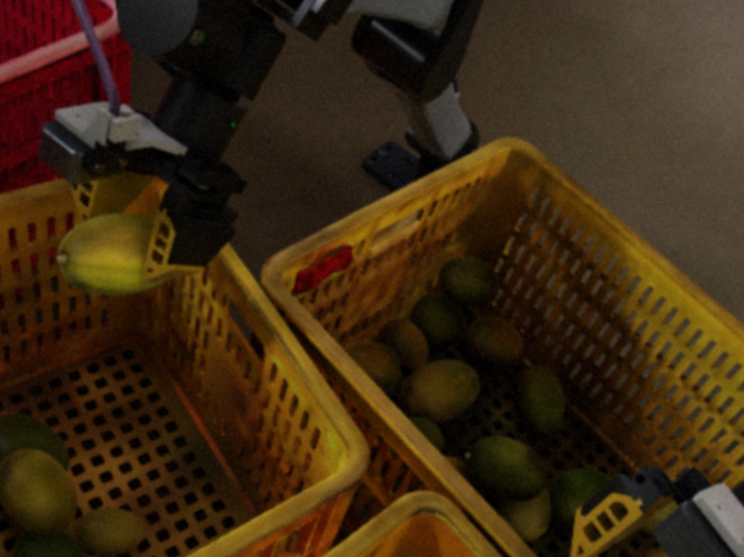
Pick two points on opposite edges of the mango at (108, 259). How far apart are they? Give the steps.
Physical size ≈ 5.9 cm
Edges: (101, 215), (115, 296)
Apparent size = √((115 − 101)² + (296 − 215)²) = 82 px
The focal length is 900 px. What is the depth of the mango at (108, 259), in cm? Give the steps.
Distance = focal length × physical size / apparent size = 900 × 5.9 / 82 = 64.8 cm
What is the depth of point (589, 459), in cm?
100.7
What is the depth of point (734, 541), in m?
0.45
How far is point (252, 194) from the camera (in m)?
1.14
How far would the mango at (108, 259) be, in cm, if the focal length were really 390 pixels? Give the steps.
Distance = focal length × physical size / apparent size = 390 × 5.9 / 82 = 28.1 cm
